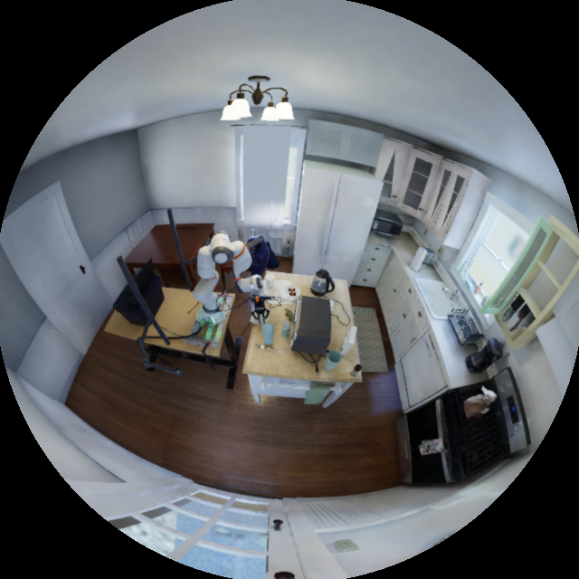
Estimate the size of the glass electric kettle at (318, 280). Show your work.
Actual span ≈ 20.5 cm
Edge pixels: (314, 271), (325, 293)
Span in pixels = √((325 - 314)² + (293 - 271)²) = 25 px
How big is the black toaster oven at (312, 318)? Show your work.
Actual span ≈ 38.8 cm
Edge pixels: (308, 352), (316, 297)
Span in pixels = √((316 - 308)² + (352 - 297)²) = 56 px
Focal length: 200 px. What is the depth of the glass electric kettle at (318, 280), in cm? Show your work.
Depth = focal length · actual span / span in pixels = 200 · 20.5 / 25 = 164.0 cm
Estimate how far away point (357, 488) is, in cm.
119.7
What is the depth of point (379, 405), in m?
1.867
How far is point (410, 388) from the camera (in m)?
1.727
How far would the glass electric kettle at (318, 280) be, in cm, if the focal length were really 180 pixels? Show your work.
Depth = focal length · actual span / span in pixels = 180 · 20.5 / 25 = 147.6 cm
